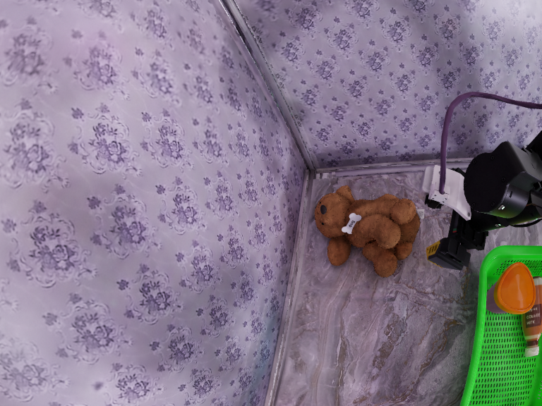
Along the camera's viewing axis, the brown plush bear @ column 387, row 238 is 0.408 m out.
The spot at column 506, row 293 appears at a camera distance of 0.254 m.
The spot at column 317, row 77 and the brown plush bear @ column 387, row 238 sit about 0.380 m from each other.
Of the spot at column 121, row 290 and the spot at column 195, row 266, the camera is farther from the spot at column 195, row 266.
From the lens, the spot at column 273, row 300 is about 0.506 m away.
